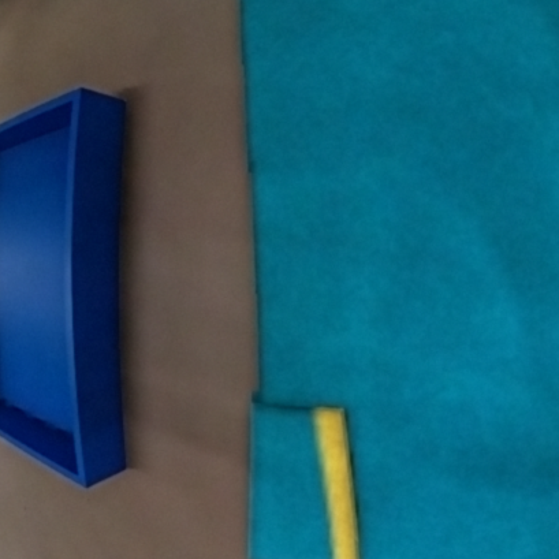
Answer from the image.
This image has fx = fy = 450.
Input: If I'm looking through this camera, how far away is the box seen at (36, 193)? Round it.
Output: 35 cm.
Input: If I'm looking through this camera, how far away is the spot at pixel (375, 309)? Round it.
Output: 22 cm.
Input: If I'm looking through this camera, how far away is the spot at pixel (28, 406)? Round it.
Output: 38 cm.
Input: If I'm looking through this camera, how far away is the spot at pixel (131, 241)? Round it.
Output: 30 cm.
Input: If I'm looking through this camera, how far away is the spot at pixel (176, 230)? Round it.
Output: 28 cm.
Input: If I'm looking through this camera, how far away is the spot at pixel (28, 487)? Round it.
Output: 40 cm.
